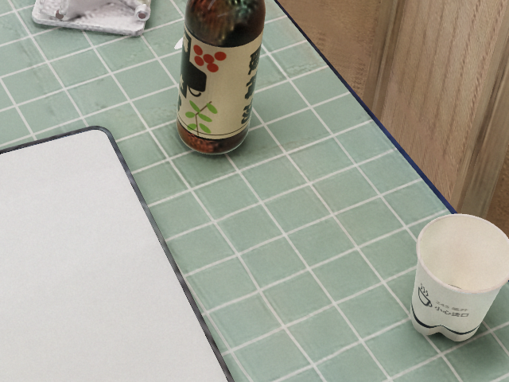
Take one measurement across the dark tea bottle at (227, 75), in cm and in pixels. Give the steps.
Real size ≈ 6.2 cm
Opposite edges: (180, 69), (255, 80)
Size in pixels = sqrt((255 - 180)^2 + (80 - 69)^2) = 76 px
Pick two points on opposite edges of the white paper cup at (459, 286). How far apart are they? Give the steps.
Real size ≈ 9.9 cm
Opposite edges: (455, 341), (466, 214)
Size in pixels = sqrt((466 - 455)^2 + (341 - 214)^2) = 127 px
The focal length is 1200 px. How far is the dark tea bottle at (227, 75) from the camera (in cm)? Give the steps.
Depth = focal length * real size / size in pixels = 1200 * 6.2 / 76 = 97.9 cm
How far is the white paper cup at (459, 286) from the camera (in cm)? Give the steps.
Depth = focal length * real size / size in pixels = 1200 * 9.9 / 127 = 93.5 cm
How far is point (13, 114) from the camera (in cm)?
103.7
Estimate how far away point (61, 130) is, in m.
1.03
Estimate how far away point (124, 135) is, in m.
1.03
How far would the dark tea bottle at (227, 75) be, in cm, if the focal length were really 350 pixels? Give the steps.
Depth = focal length * real size / size in pixels = 350 * 6.2 / 76 = 28.6 cm
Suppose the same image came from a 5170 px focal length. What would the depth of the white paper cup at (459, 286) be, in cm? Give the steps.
Depth = focal length * real size / size in pixels = 5170 * 9.9 / 127 = 403.0 cm
